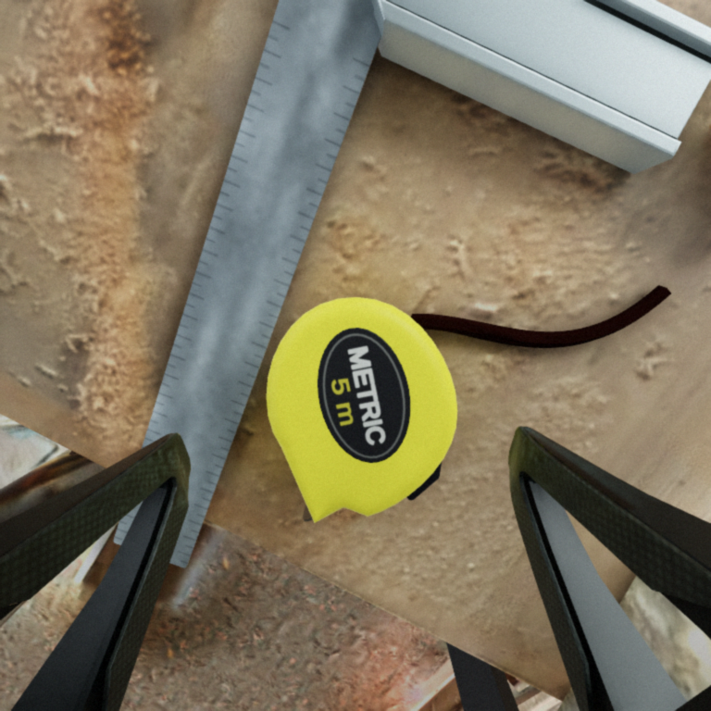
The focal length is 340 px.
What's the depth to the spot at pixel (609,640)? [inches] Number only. 2.8
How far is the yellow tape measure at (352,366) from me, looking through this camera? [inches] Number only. 4.9
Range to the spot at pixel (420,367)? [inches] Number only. 4.9
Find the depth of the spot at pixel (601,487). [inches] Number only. 2.6
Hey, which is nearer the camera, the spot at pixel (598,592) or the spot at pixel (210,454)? spot at pixel (598,592)
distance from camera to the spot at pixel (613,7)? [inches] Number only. 4.7
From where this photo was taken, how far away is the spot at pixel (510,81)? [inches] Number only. 4.9
